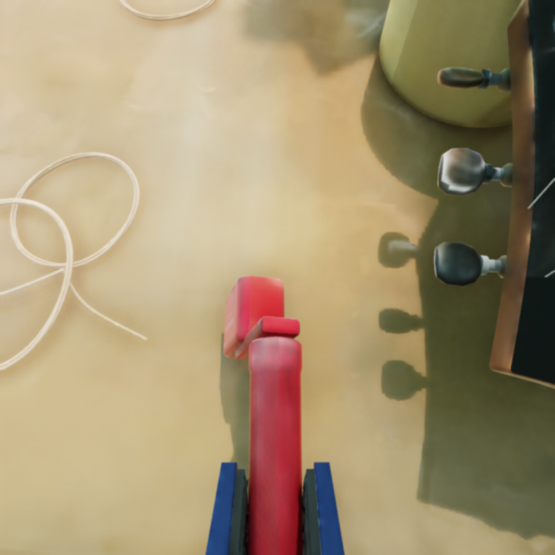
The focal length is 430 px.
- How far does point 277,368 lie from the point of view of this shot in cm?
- Roughly 11.6 centimetres.
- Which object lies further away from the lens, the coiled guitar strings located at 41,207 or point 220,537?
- The coiled guitar strings located at 41,207.
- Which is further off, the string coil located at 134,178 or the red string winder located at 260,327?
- The string coil.
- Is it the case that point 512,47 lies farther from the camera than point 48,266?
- No.
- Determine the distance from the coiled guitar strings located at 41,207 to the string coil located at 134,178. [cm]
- Roughly 4.3 centimetres.
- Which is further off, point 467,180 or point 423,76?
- Point 423,76.
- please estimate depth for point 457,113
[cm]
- Roughly 20.8 centimetres.
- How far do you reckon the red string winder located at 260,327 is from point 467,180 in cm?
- Roughly 8.0 centimetres.
